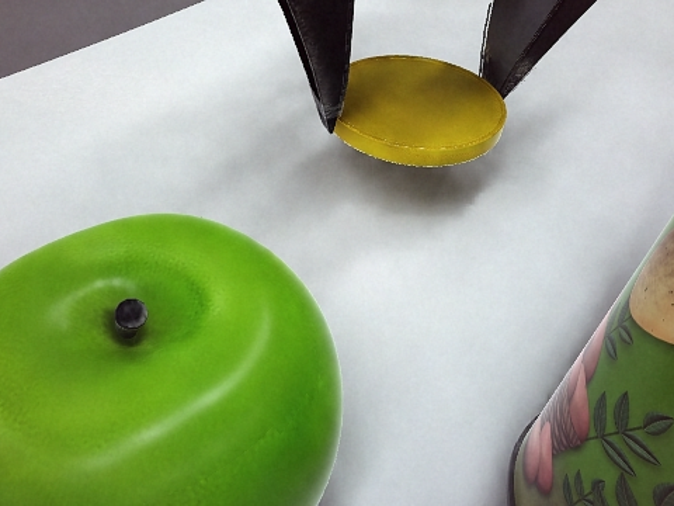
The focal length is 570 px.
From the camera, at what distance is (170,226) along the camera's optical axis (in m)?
0.11

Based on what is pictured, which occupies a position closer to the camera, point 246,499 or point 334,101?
point 246,499

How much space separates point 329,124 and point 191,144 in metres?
0.07

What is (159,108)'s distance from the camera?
267 millimetres

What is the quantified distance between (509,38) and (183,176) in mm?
139

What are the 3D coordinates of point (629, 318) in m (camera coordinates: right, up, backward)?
(0.052, -0.012, -0.101)

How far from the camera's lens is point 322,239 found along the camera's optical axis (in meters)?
0.21

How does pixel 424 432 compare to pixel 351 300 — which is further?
pixel 351 300

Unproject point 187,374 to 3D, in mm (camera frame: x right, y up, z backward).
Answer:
(-24, -19, -89)

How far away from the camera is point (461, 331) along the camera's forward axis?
0.19 m

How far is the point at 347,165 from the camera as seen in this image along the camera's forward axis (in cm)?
24.6

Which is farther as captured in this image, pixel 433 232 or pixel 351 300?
pixel 433 232

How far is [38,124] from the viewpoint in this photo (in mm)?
252

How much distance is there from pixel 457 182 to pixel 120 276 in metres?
0.17

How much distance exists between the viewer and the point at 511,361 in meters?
0.18

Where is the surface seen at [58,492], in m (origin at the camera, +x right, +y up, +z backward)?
(-0.039, -0.034, -0.080)

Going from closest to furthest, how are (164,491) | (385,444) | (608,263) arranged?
(164,491) → (385,444) → (608,263)

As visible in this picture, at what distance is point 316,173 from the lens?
241 mm

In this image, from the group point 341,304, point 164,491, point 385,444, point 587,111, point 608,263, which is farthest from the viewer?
point 587,111

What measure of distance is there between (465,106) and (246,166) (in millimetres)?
93

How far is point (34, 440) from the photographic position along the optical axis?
3.24 inches

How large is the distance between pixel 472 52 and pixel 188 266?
0.895 feet
